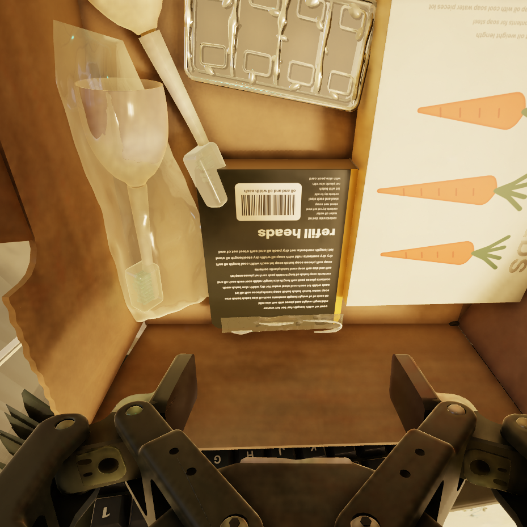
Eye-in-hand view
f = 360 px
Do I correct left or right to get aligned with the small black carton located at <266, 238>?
Left
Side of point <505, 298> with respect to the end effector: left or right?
Right
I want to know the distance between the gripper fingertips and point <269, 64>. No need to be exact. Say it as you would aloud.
Thirteen centimetres
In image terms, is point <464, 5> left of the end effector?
No
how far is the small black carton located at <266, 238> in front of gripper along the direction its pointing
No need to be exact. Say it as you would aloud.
Five centimetres
